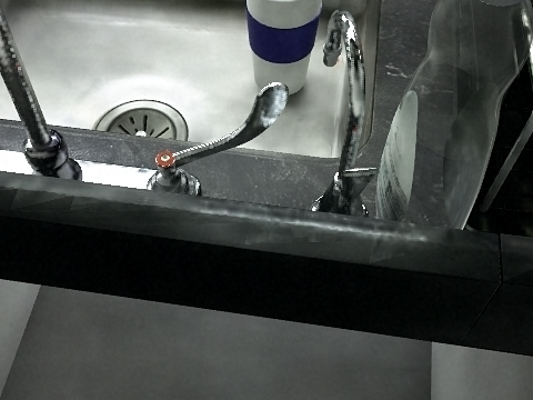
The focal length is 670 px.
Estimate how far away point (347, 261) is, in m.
0.43
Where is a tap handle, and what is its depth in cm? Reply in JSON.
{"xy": [273, 107], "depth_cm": 52.4}
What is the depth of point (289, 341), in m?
1.31
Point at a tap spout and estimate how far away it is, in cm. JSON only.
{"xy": [26, 98], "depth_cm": 48.7}
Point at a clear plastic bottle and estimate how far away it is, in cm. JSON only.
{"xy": [439, 128], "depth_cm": 41.2}
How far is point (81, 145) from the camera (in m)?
0.62
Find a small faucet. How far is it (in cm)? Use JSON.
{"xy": [350, 198], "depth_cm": 51.3}
